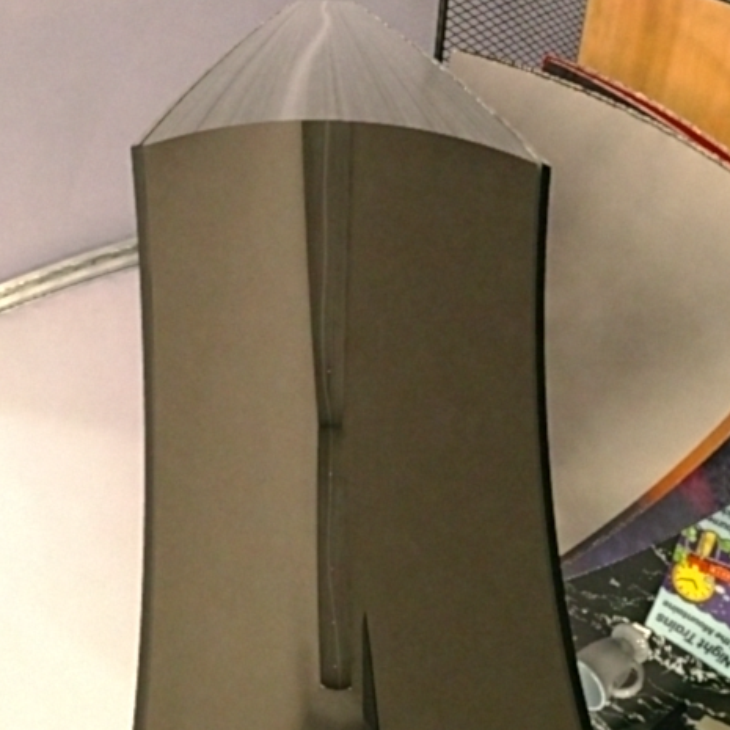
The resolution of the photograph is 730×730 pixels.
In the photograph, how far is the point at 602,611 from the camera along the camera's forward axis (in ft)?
1.49

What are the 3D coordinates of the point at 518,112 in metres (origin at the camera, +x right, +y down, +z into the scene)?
(0.049, -0.079, 0.112)

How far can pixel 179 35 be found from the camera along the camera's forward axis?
0.669ft

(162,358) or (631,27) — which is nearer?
(162,358)

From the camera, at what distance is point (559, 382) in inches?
5.32

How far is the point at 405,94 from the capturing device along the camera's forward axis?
0.061 ft

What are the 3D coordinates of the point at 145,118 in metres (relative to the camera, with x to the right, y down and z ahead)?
(-0.174, -0.200, 0.270)

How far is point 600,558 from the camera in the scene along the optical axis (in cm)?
16.7

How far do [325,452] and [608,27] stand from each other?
0.882 feet

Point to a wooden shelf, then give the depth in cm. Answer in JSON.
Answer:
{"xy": [715, 83], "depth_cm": 9.8}

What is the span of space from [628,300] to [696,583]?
388 millimetres

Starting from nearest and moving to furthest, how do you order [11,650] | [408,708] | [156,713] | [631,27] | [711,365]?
[156,713]
[408,708]
[711,365]
[631,27]
[11,650]

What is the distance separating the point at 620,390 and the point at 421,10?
31.0cm

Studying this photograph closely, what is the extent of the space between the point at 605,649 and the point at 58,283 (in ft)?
2.55

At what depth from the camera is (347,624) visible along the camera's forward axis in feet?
0.60

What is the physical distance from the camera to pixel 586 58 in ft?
0.48

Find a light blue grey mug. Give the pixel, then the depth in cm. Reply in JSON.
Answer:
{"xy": [614, 660], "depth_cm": 35.9}

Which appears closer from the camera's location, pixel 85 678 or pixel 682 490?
pixel 682 490

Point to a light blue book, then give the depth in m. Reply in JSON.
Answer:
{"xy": [711, 600], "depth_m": 0.269}

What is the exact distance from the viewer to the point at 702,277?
8.0 cm
